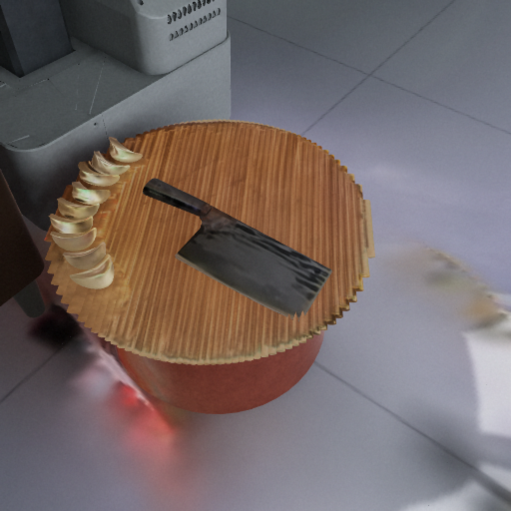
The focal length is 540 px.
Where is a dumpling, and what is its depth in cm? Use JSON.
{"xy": [86, 239], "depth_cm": 70.6}
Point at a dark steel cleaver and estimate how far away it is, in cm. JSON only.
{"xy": [278, 289], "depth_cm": 67.8}
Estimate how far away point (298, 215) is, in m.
0.764
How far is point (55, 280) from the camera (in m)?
0.685
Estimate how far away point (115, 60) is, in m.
0.981
